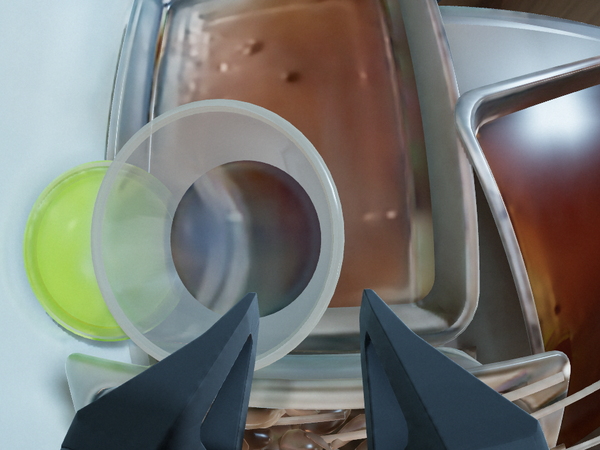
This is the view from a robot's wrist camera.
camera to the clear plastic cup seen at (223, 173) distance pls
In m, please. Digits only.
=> 0.218
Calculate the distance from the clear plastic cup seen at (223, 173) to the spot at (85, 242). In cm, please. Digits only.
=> 11.3
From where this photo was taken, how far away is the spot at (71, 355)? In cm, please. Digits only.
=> 16.5
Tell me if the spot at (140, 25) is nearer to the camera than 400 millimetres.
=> yes
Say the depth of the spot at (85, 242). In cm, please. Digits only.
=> 19.7
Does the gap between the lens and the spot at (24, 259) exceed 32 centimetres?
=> no
